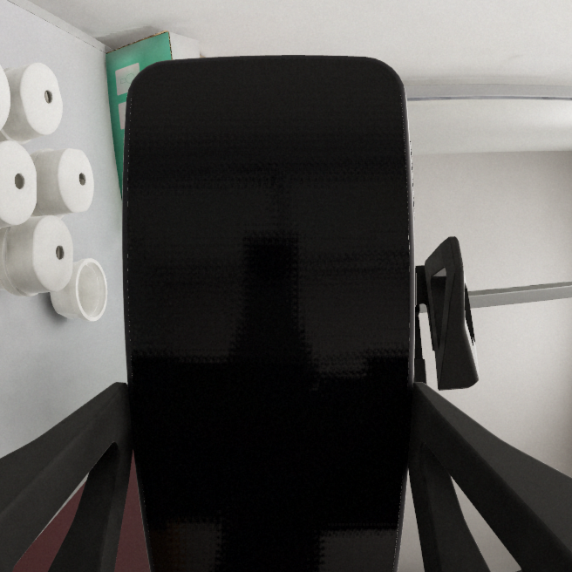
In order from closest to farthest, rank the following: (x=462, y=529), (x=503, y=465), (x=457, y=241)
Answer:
(x=503, y=465) < (x=462, y=529) < (x=457, y=241)

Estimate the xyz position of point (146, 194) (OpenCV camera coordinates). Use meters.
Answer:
(-0.032, -0.020, 0.098)

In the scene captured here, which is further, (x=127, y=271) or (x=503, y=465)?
(x=127, y=271)

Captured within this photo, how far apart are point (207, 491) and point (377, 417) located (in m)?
0.045

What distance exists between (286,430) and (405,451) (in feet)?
0.097

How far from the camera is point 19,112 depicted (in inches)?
8.43

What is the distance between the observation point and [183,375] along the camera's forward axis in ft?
0.331

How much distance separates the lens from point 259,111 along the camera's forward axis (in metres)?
0.098

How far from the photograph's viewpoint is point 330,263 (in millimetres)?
101

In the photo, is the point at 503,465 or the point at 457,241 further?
the point at 457,241

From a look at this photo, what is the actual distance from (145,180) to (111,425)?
0.180 feet

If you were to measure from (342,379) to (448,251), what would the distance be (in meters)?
0.083

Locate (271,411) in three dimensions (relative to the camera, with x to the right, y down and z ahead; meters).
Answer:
(-0.003, 0.029, 0.102)

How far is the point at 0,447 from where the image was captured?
0.252m

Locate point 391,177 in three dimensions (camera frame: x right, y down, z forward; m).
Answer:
(0.024, -0.024, 0.100)

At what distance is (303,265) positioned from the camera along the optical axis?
0.100 m

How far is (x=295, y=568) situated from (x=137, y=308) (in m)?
0.078

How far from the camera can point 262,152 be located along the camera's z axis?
3.89 inches

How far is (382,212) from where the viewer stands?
0.100 metres

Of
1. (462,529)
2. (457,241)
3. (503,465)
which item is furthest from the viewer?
(457,241)

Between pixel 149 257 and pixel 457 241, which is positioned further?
pixel 457 241

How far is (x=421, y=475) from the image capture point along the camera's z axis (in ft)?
0.308
